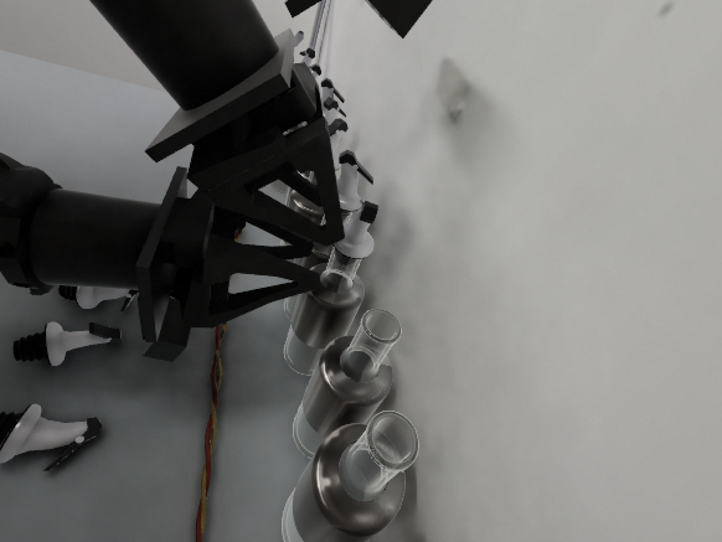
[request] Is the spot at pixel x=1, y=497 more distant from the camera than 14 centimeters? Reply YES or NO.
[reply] YES
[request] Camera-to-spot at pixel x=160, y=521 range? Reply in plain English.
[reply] Approximately 22.8 centimeters.
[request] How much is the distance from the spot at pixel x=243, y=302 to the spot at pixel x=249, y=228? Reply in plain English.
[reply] 25.5 centimeters
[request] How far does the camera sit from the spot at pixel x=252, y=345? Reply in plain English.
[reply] Maybe 33.7 centimeters.
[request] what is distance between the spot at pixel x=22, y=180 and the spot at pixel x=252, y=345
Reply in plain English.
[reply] My estimate is 21.1 centimeters.
